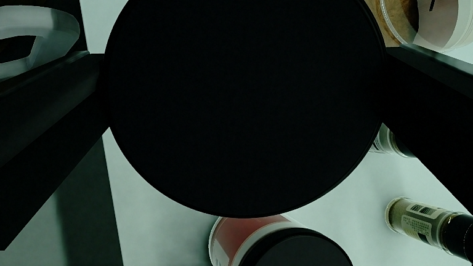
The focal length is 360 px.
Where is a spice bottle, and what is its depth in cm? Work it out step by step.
Position in the image: (401, 221)
Edge pixels: (418, 240), (428, 204)
Span in the image = sqrt((428 - 418)**2 + (240 - 204)**2) = 37 px
True span ~ 3.6 cm
Depth = focal length * true span / span in the image = 360 * 3.6 / 37 = 35.0 cm
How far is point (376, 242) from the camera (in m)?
0.390
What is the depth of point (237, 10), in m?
0.096
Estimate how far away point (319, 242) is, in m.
0.239
